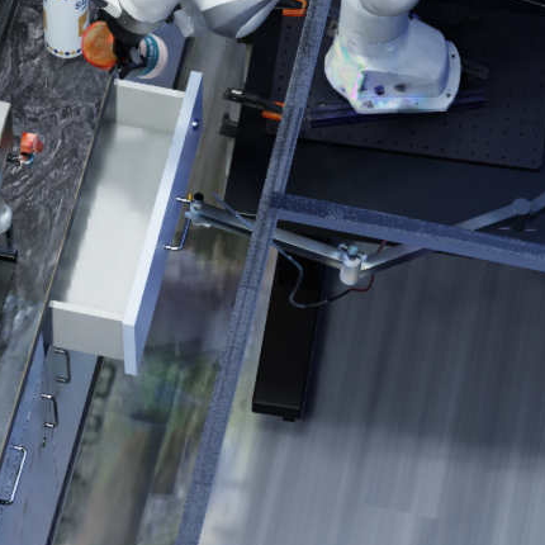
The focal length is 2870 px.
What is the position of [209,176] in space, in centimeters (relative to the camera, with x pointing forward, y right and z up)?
(556.3, -12.2, 18.6)

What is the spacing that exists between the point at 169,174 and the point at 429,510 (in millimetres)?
967

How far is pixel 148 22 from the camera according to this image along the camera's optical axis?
4.194 metres

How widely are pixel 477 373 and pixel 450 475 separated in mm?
223

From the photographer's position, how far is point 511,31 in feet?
15.791

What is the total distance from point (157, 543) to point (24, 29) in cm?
102.5

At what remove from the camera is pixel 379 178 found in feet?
15.305

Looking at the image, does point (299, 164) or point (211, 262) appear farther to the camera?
point (211, 262)

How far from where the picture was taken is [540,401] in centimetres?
534.1

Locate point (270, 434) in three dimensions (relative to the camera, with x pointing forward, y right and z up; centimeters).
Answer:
(528.2, -0.4, -29.7)

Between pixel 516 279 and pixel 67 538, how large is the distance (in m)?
1.004

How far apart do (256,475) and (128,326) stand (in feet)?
2.804

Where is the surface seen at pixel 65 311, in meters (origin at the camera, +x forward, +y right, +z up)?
(4.495, -0.325, -0.061)

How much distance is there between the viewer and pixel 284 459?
17.245 ft

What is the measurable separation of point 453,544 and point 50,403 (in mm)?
865

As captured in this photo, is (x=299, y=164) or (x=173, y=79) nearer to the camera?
(x=299, y=164)

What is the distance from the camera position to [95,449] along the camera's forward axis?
5.250 metres

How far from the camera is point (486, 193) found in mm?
4659

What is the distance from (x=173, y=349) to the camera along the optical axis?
17.599 ft

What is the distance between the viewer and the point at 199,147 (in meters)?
5.597
